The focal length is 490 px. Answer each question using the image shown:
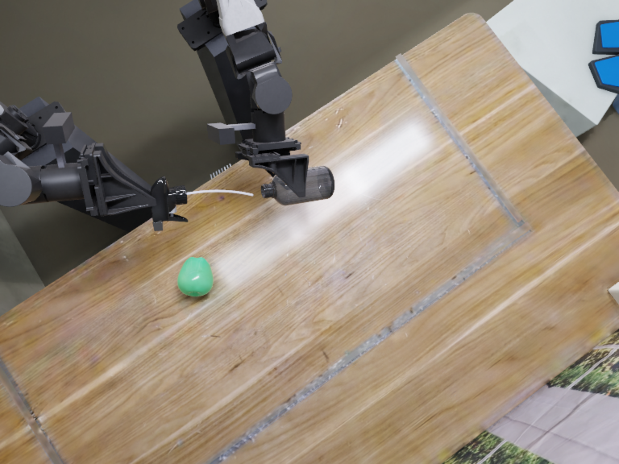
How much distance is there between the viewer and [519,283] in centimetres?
102.5

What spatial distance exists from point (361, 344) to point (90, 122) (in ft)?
4.99

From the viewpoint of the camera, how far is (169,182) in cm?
193.2

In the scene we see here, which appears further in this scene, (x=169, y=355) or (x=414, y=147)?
(x=414, y=147)

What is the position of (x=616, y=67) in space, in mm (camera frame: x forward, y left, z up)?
(1744, -1083, 582)

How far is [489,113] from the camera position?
1.08 meters

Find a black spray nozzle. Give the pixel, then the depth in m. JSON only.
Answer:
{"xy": [160, 213], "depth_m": 0.820}

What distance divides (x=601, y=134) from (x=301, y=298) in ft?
5.37

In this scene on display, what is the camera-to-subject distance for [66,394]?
3.202 feet

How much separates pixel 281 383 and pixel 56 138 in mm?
602

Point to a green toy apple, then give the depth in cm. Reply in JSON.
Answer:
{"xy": [196, 282], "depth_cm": 94.3}

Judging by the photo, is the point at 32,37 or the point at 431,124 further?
the point at 32,37

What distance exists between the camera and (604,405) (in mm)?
785

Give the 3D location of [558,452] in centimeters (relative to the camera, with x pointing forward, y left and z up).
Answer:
(75.0, -37.9, -33.5)

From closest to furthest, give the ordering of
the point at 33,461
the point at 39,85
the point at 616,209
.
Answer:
the point at 33,461 < the point at 616,209 < the point at 39,85

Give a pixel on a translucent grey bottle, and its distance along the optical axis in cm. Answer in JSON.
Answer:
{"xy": [283, 194], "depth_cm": 87.3}

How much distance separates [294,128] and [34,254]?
52.74 inches

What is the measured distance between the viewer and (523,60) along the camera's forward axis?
1.77 m

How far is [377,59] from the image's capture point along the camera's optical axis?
6.640 feet

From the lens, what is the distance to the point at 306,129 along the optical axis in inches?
41.93
